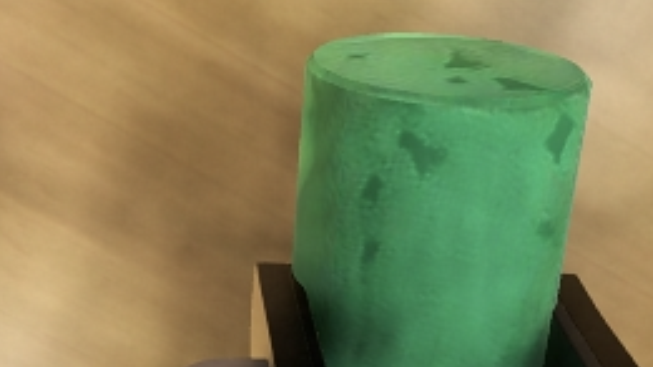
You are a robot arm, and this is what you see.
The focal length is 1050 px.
Looking at this photo, what's the depth of point column 144, row 41? Reply in plain English.
Looks like 0.183m.
Looking at this photo, what's the depth of point column 649, row 54? Reply in plain English.
Looks like 0.197m.
Looking at this photo, what's the depth of point column 372, row 338? Reply in plain English.
Looks like 0.141m.
Looking at this photo, what's the depth of point column 460, row 343? Reply in plain English.
Looks like 0.140m.
Looking at this photo, what's the depth of point column 601, row 61? Reply in plain English.
Looks like 0.196m.
Looking at this photo, what's the depth of point column 377, row 209? Reply in plain English.
Looks like 0.135m.
